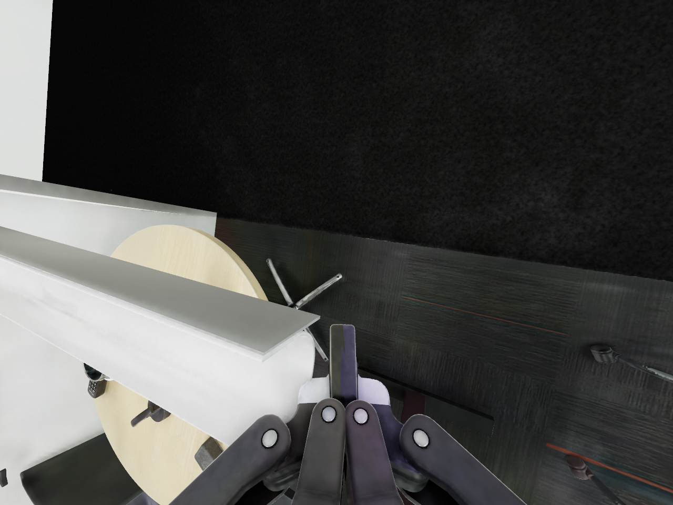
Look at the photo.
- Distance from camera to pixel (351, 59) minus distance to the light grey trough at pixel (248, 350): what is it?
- roughly 42.6 inches
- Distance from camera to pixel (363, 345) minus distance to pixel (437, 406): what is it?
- roughly 7.3 inches
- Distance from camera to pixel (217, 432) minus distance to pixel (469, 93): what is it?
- roughly -33.8 inches
